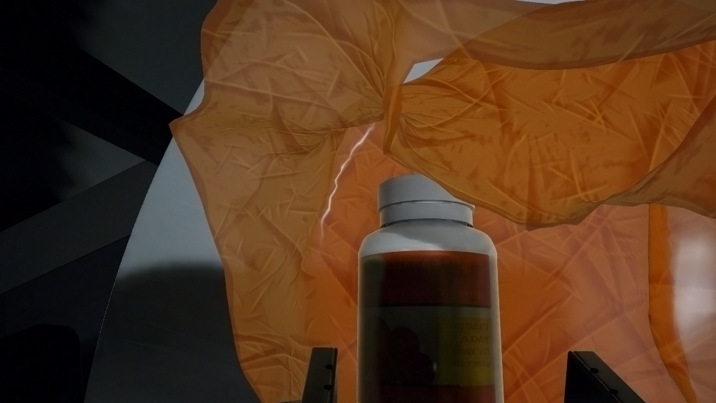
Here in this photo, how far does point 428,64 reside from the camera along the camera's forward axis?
271mm

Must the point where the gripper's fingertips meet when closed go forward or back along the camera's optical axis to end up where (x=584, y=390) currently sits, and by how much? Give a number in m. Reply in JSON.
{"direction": "back", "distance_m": 0.019}

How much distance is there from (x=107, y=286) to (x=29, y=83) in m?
0.780

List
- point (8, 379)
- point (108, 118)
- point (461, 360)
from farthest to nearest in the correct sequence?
point (108, 118), point (8, 379), point (461, 360)

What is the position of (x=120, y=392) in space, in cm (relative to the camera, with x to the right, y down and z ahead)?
(-12.3, 9.9, 28.4)

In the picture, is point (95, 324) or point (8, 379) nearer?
point (8, 379)

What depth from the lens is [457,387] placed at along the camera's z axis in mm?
182

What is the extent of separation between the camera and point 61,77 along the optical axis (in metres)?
1.122

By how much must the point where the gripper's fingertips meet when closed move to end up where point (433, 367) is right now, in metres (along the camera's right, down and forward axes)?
(-0.001, 0.005, 0.019)

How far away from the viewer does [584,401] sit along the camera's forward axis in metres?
0.144

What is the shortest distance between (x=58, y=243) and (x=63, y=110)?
77.0 centimetres

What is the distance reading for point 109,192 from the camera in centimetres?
172.5

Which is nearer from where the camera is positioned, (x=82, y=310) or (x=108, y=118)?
(x=108, y=118)

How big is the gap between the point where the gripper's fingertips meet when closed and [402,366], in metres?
0.025

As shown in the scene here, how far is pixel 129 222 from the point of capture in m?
1.664

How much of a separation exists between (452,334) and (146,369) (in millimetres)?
176

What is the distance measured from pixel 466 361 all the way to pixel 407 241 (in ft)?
0.148

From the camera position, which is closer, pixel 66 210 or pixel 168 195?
pixel 168 195

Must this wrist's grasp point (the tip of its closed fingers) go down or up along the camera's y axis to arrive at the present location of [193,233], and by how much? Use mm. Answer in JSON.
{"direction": "up", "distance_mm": 34}

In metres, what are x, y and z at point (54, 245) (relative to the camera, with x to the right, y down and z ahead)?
(-0.966, 0.142, 1.744)

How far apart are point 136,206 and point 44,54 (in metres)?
0.651

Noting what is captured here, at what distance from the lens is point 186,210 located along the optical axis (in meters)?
0.298

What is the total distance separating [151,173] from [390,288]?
5.352 ft

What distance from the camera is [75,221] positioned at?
5.716 feet

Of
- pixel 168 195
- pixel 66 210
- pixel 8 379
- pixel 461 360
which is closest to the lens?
pixel 461 360

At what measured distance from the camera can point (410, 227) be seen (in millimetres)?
199

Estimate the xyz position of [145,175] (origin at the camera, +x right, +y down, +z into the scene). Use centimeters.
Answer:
(-65.6, -7.9, 169.1)
